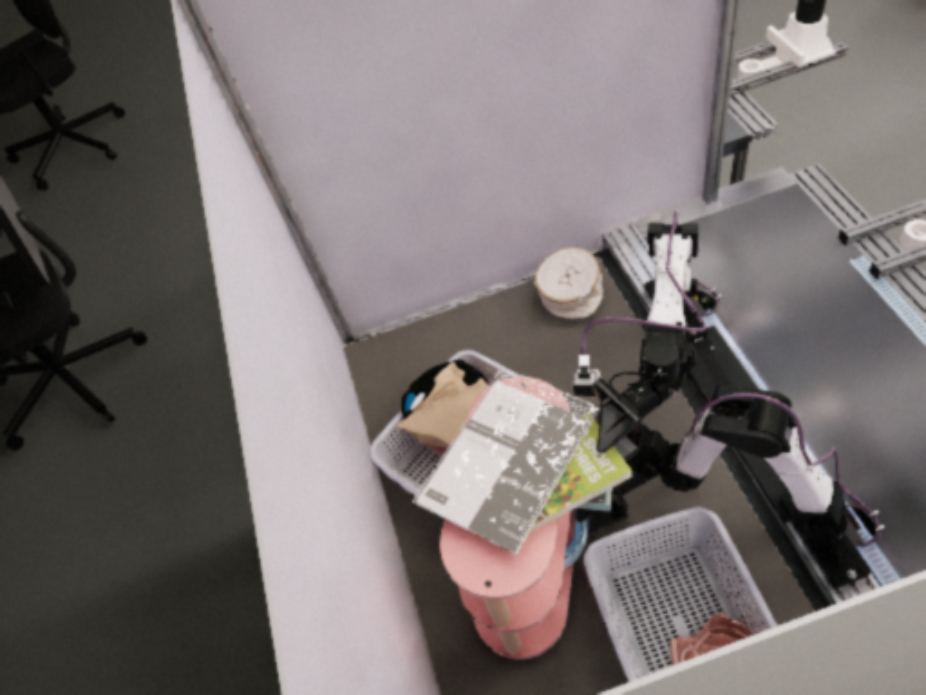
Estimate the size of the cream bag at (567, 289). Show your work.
Real size ≈ 17.2 cm
Edge pixels: (567, 248), (567, 318)
Size in pixels = 318 - 248 = 70 px
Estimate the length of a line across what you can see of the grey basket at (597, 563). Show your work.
Real size ≈ 27.2 cm
Edge pixels: (602, 615), (742, 561)
Size in pixels = sqrt((742 - 602)^2 + (615 - 561)^2) = 150 px
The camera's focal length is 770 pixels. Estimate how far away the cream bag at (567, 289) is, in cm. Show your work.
Distance = focal length * real size / size in pixels = 770 * 17.2 / 70 = 189.2 cm
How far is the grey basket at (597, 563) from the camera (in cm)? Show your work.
Distance = focal length * real size / size in pixels = 770 * 27.2 / 150 = 139.6 cm
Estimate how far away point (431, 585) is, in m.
1.57
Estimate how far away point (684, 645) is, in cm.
141.2
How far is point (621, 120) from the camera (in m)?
1.81
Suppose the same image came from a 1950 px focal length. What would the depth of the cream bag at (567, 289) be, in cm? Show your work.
Distance = focal length * real size / size in pixels = 1950 * 17.2 / 70 = 479.1 cm
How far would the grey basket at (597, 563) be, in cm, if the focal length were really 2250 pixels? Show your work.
Distance = focal length * real size / size in pixels = 2250 * 27.2 / 150 = 408.0 cm
